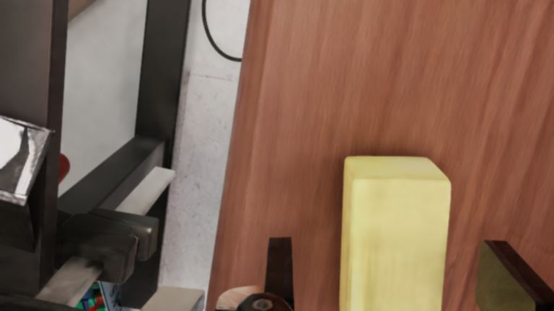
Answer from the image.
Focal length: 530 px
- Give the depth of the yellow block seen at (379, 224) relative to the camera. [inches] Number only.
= 6.3
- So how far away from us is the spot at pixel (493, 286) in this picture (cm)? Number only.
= 15.0
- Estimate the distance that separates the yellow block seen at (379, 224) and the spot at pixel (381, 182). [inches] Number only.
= 0.5
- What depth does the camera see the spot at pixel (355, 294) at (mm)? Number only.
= 166
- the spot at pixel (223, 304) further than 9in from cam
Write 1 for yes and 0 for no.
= 0
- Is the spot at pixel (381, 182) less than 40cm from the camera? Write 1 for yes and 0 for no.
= 1
